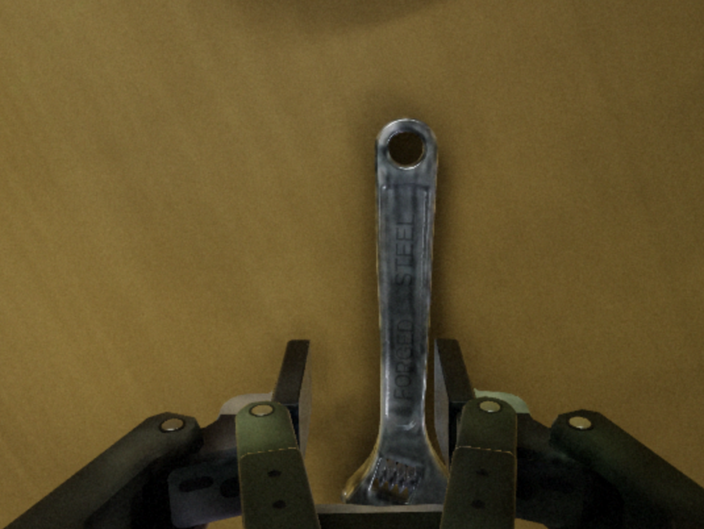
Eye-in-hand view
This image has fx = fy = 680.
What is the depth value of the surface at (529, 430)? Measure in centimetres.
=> 15.1 centimetres.
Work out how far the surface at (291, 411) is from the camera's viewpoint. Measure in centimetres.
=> 15.9 centimetres.
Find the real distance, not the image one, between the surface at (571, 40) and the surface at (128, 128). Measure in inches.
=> 4.8 inches.
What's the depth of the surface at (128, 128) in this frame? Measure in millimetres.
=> 191 millimetres.
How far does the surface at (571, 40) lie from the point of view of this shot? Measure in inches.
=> 7.0 inches.
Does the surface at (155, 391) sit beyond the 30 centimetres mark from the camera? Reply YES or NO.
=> NO.
